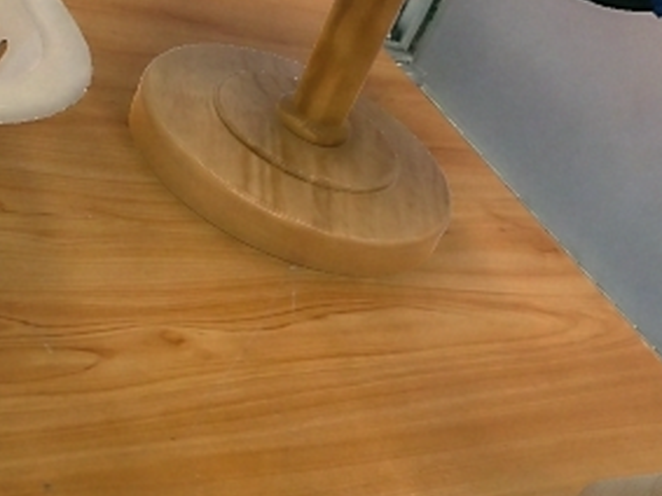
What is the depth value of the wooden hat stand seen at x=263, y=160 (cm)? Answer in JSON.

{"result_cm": 51.0}

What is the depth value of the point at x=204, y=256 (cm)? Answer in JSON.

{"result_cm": 47.6}

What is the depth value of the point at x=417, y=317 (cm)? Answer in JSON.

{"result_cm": 50.7}

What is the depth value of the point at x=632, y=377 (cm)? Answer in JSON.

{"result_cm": 54.4}

